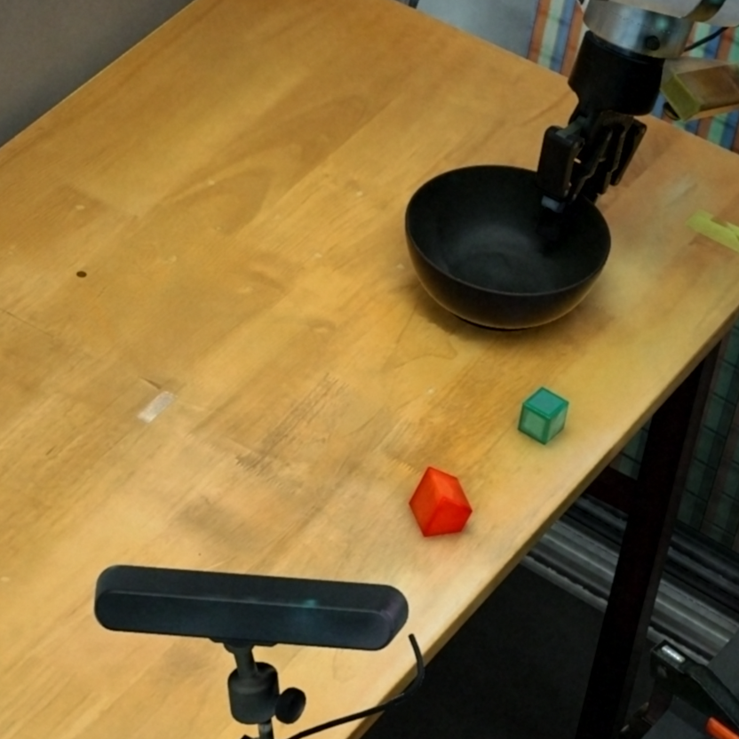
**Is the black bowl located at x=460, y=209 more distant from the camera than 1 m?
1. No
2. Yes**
2. Yes

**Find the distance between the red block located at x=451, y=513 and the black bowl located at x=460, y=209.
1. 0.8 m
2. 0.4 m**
2. 0.4 m

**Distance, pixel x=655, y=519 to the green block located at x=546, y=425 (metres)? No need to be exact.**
0.5 m

